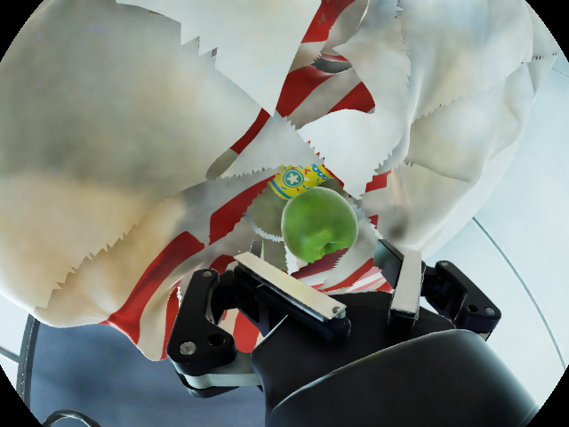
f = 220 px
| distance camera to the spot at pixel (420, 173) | 138 mm. |
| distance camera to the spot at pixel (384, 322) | 74 mm. |
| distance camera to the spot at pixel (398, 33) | 52 mm. |
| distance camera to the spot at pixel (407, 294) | 73 mm. |
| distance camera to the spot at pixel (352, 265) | 276 mm. |
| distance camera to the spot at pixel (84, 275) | 75 mm. |
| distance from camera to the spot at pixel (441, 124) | 105 mm. |
